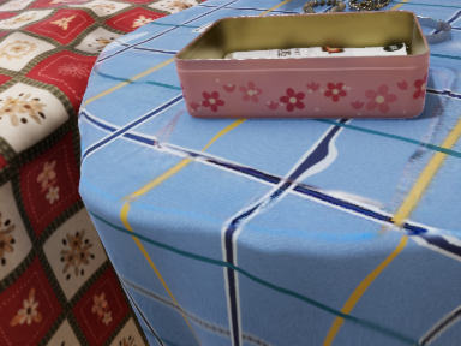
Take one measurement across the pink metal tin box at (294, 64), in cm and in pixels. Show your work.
Physical size ~ 19.6 cm
Edges: (175, 64), (429, 64)
Apparent size = 429 - 175 = 254 px
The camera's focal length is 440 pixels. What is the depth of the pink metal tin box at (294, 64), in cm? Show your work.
Distance = focal length * physical size / apparent size = 440 * 19.6 / 254 = 34.0 cm
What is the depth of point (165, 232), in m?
0.291
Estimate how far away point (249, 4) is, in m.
0.662
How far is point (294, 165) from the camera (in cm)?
31.5
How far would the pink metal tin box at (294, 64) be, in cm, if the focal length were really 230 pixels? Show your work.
Distance = focal length * physical size / apparent size = 230 * 19.6 / 254 = 17.7 cm
